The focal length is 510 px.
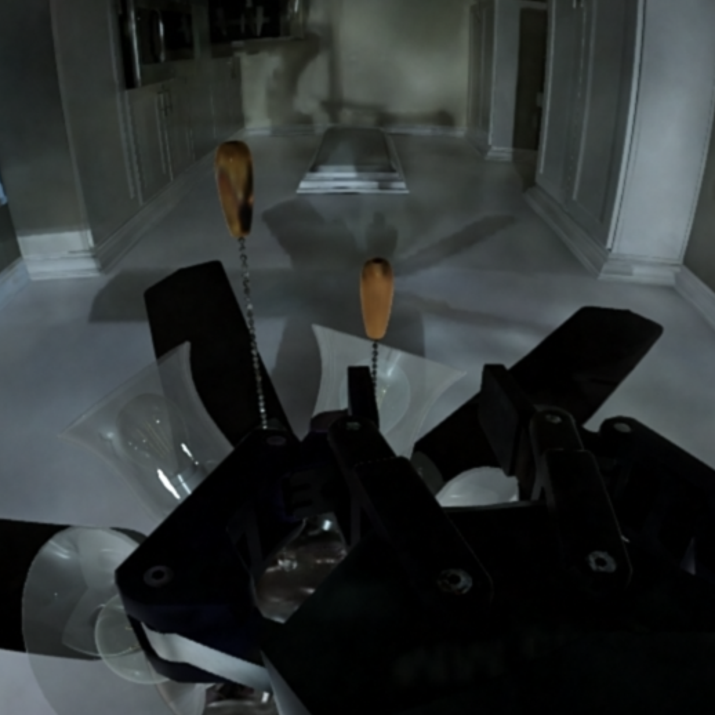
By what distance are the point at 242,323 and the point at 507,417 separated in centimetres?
59.9

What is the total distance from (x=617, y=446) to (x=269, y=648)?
0.095 metres

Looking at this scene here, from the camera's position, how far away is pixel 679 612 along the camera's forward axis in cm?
6.7

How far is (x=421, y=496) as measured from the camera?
0.296 ft

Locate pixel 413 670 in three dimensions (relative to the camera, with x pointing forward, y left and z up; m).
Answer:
(0.062, -0.008, -0.044)

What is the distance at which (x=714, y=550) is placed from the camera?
0.080 meters

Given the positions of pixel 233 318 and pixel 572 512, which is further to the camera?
pixel 233 318

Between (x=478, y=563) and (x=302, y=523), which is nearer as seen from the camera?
(x=478, y=563)

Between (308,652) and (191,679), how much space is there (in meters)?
0.032

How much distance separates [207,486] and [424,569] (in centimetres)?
4.8

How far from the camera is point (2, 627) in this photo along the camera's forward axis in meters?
0.327

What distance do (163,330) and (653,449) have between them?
2.341ft

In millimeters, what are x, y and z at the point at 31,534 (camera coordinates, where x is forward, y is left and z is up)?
(395, 312, -171)

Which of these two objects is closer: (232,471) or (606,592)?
(606,592)

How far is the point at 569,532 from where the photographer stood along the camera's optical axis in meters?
0.080

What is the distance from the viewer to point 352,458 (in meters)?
0.109

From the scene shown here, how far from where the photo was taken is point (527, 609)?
7.2 centimetres

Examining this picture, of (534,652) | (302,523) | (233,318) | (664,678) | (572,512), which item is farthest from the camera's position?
(233,318)

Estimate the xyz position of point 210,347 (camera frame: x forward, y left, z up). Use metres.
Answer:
(0.671, 0.200, 0.014)

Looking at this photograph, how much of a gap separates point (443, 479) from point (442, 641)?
44.0 centimetres

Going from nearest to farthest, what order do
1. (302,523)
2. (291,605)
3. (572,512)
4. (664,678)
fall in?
(664,678)
(572,512)
(302,523)
(291,605)

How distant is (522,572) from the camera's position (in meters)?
0.080

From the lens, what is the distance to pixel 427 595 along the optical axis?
69 millimetres
